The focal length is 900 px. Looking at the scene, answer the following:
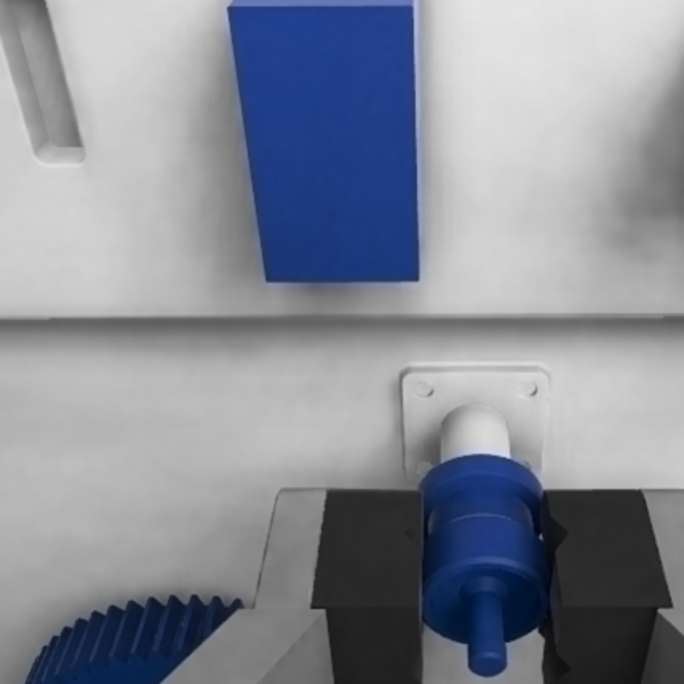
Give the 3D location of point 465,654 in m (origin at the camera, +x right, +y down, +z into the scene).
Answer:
(0.019, 0.049, 0.137)

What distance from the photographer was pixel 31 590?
0.444 feet

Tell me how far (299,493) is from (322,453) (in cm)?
2.7

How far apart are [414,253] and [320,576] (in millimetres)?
30

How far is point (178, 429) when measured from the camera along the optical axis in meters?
0.12

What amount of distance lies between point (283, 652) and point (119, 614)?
71 mm

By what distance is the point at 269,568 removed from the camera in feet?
0.27

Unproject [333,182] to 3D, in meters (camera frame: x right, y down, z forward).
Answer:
(-0.001, -0.012, 0.068)

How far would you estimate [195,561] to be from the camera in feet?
0.42

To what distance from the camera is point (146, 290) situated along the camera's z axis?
0.311 ft

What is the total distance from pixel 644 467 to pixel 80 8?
3.22 inches

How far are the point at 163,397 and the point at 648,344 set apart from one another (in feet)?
0.19

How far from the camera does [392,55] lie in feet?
0.21

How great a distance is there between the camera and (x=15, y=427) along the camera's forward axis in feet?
0.39

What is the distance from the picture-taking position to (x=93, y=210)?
0.09 metres

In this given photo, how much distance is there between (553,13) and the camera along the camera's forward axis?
7.6 cm

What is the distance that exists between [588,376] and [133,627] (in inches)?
2.97

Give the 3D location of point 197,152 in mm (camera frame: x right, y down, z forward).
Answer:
(-13, -17, 86)
